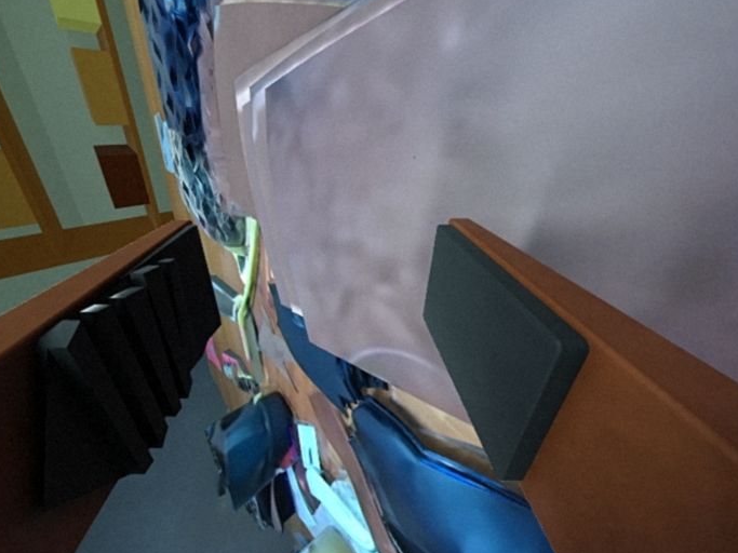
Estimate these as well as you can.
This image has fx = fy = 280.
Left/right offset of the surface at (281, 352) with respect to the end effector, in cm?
Relative to the jaws, the side-to-side position of the surface at (281, 352) is 7.9 cm left.
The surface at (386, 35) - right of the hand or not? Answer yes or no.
Yes.
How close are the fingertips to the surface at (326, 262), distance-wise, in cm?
Straight-line range from the fingertips to the surface at (326, 262): 9.5 cm.
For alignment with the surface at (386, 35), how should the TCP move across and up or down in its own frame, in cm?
In the end effector's frame, pointing the fingers straight at the surface at (386, 35) calls for a shift of 2.1 cm right and 6.0 cm up.
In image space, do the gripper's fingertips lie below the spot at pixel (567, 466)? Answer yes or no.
No.
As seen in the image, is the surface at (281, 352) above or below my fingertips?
The surface at (281, 352) appears below the fingertips in the image.
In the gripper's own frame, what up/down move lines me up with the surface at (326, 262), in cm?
The up/down offset of the surface at (326, 262) from the tool axis, in the gripper's own frame, is 4.2 cm down.
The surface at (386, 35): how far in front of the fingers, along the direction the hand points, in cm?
Projected onto the approach axis, the distance from the fingertips to the surface at (386, 35) comes to 6.0 cm.
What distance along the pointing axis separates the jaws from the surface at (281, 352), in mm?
The forward offset of the surface at (281, 352) from the gripper's fingertips along the gripper's axis is 276 mm.
